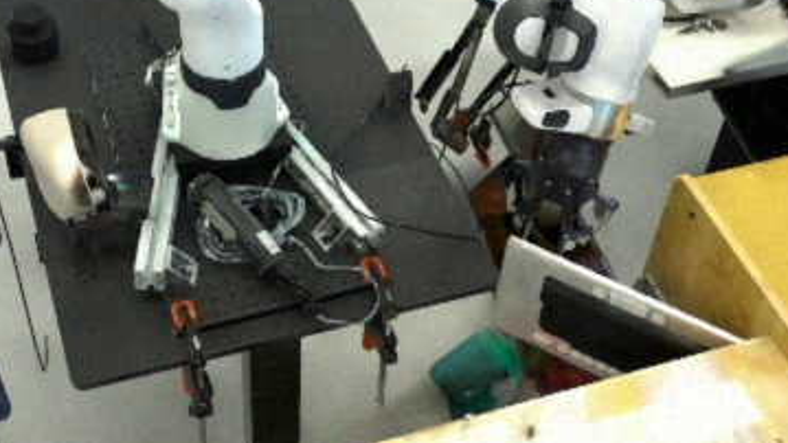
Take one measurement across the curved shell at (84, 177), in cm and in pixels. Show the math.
Real span ≈ 20.3 cm
Endpoints: (23, 123), (135, 223)
Span in the image = sqrt((135 - 23)^2 + (223 - 123)^2) = 150 px
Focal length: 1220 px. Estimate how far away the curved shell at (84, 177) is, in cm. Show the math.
Depth = focal length * real span / span in the image = 1220 * 20.3 / 150 = 165.1 cm
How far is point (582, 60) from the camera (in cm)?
131.5
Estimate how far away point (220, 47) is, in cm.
160.9
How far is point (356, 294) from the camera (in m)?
1.678
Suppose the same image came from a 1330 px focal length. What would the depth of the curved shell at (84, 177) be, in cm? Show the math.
Depth = focal length * real span / span in the image = 1330 * 20.3 / 150 = 180.0 cm
